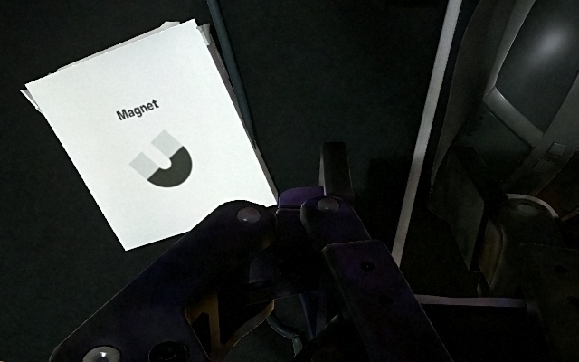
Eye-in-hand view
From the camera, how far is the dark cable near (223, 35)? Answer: About 23.0 cm.
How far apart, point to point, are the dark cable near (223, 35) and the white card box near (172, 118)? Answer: approx 4.3 cm
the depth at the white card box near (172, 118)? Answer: It's about 24.0 cm away.
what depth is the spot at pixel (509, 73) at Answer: Somewhere near 18.3 cm.
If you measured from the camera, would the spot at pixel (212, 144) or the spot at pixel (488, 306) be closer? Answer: The spot at pixel (488, 306) is the nearer one.
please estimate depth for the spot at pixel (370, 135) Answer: That's 25.2 cm.
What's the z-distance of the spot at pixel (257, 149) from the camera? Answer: 25.4 cm, roughly.
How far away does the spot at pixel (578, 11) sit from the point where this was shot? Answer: 17.3 cm.
